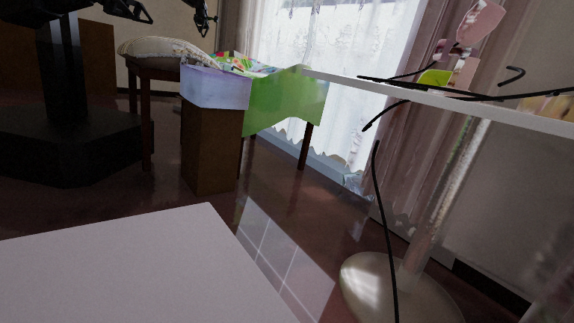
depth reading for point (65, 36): 116 cm
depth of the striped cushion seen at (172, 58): 120 cm
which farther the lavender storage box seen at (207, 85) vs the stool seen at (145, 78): The stool
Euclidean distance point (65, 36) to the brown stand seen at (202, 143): 81 cm
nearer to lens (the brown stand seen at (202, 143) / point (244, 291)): Point (244, 291)
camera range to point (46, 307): 32 cm
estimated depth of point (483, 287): 100 cm
